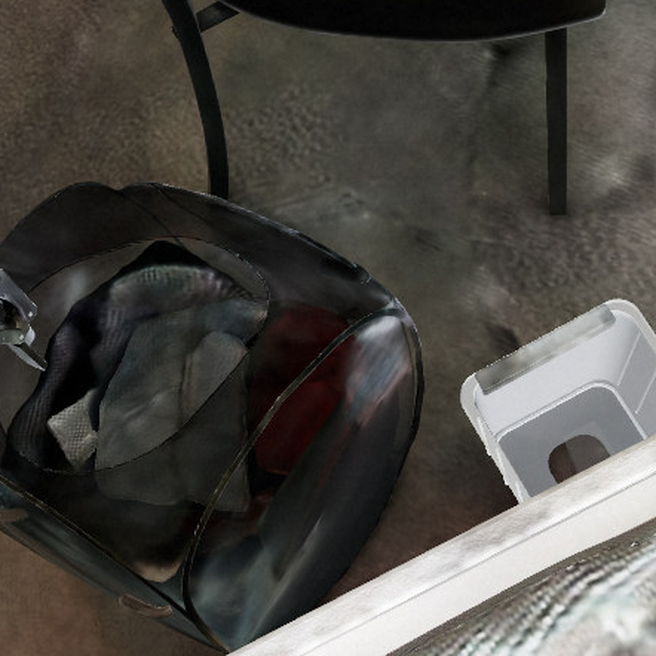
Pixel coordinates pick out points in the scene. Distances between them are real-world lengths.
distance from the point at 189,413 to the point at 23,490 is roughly 0.9ft
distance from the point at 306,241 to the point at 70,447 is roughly 1.3ft
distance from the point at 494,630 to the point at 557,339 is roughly 2.6ft
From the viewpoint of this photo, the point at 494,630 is 3.0ft away.
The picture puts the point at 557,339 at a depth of 5.4ft.
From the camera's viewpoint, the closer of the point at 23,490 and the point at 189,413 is the point at 23,490.
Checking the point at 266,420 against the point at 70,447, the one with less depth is the point at 266,420.
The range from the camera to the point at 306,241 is 4.2ft.
